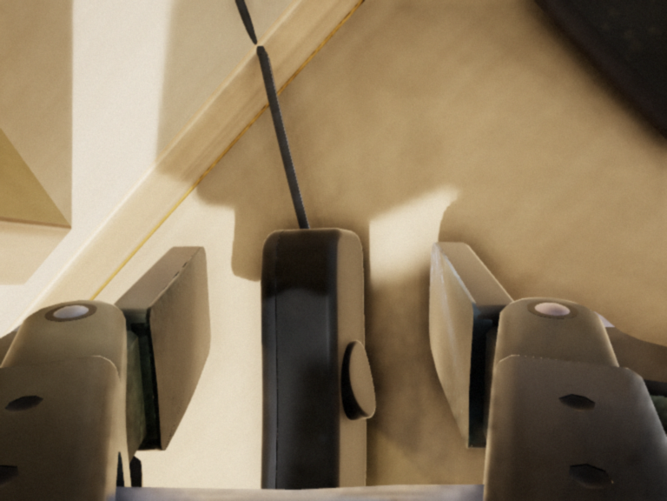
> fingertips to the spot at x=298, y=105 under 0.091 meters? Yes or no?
Yes.
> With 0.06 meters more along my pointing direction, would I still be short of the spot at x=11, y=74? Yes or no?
No.
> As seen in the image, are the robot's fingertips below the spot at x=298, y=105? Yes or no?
Yes.
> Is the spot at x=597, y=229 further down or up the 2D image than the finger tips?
Up.
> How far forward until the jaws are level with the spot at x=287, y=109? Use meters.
0.026
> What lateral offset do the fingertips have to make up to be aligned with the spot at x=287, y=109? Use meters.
0.008 left
